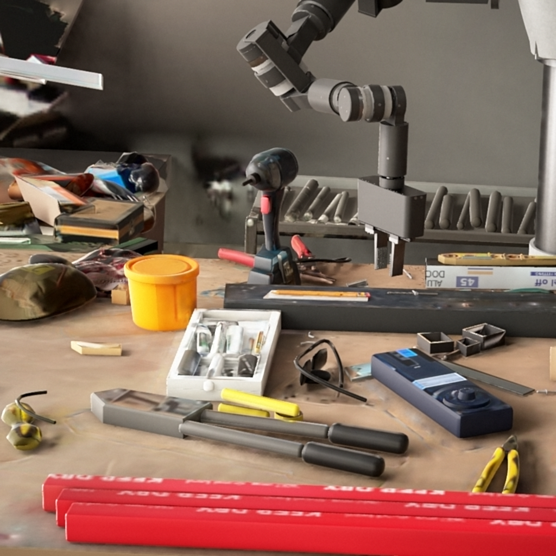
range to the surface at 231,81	4.75 metres
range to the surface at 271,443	2.67 metres
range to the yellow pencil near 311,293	3.22 metres
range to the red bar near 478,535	2.37 metres
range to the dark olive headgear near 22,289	3.21 metres
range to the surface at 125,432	2.77 metres
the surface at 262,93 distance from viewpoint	4.75 metres
